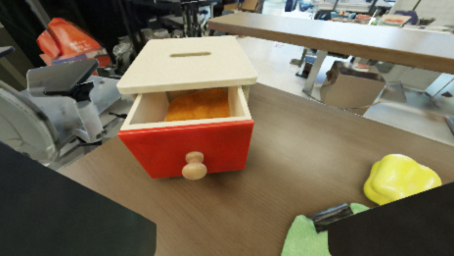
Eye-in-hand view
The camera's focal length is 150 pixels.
Input: In gripper coordinates, how is the wooden chest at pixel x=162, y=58 offset from the fingertips?
Output: Left by 8.6 cm / up by 12.9 cm / forward by 12.9 cm
Input: Pixel x=329, y=32: still ahead of the fingertips after they advance 30 cm in the direction they face? (yes/no)
Output: No
Input: What distance is pixel x=210, y=39 from the camera at?
Output: 25.6 cm
Input: right of the claw: pixel x=210, y=39? (yes/no)
Output: No
Input: How do I reposition the tool tip sideways and up or down so it's aimed at pixel x=329, y=32?
Output: Right by 15.8 cm / up by 18.1 cm
Input: Relative to the claw's center line in the wrist camera, how far up or down is pixel x=210, y=39?
Output: Up by 18.2 cm
